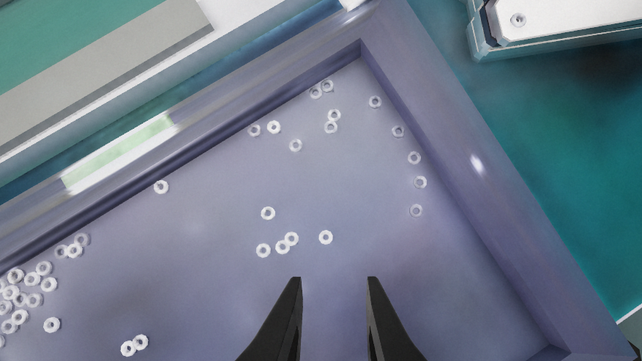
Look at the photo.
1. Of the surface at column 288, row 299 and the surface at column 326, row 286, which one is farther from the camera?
The surface at column 326, row 286
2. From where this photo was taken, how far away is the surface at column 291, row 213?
175 millimeters
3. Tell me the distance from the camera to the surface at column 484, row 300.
169 millimeters
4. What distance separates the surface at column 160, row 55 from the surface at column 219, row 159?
52 millimeters
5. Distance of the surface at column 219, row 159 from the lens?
179 millimeters
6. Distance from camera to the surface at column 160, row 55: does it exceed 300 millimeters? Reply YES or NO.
NO
